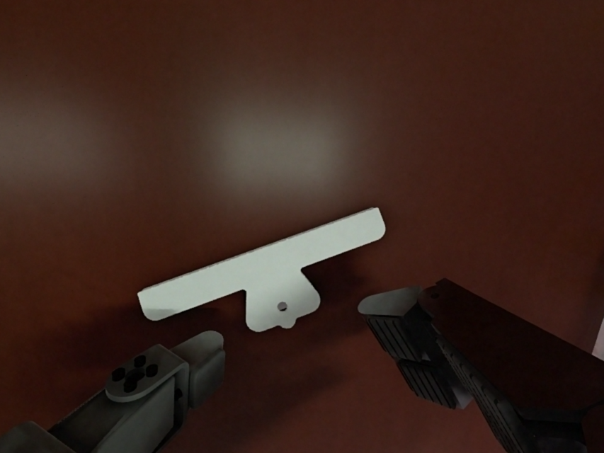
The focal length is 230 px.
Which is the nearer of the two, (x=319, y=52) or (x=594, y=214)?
(x=319, y=52)

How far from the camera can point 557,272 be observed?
203 mm

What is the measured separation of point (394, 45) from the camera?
0.440 feet

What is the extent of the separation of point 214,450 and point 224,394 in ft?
0.16

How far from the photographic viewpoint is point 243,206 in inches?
5.16

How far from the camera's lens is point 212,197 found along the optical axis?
0.413ft

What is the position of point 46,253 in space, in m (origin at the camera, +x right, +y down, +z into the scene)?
(-0.140, 0.014, 0.109)

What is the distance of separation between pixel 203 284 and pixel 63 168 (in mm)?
94

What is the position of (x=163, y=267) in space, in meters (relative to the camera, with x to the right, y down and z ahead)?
(-0.083, 0.024, 0.127)

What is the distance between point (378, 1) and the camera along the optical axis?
0.418ft

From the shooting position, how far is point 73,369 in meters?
0.12

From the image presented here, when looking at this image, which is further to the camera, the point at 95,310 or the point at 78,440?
the point at 95,310

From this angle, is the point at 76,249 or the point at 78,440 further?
the point at 76,249

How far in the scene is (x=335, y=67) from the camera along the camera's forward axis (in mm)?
128

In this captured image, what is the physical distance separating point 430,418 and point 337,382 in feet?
0.33

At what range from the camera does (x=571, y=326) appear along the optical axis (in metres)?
0.22

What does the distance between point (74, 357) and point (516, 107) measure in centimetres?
31.8
